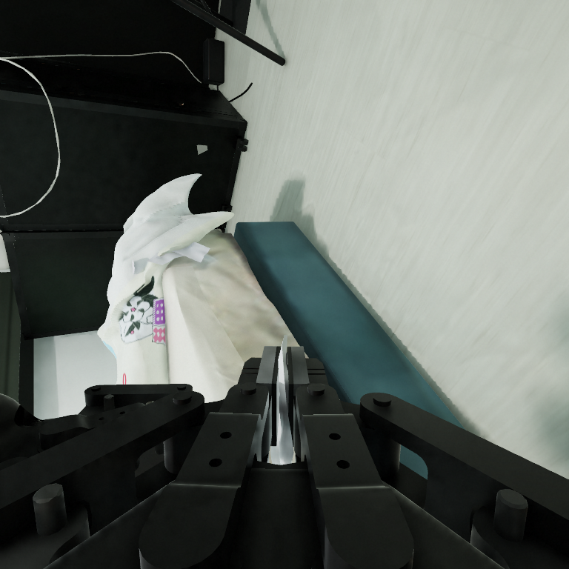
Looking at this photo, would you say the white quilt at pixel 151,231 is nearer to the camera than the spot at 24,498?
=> No
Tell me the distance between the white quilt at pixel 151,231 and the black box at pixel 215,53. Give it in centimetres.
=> 109 cm
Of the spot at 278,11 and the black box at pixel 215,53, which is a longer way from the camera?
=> The black box at pixel 215,53
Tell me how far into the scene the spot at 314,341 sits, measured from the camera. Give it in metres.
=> 0.78 m
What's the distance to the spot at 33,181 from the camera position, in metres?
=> 1.27 m
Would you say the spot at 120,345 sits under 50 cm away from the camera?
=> No
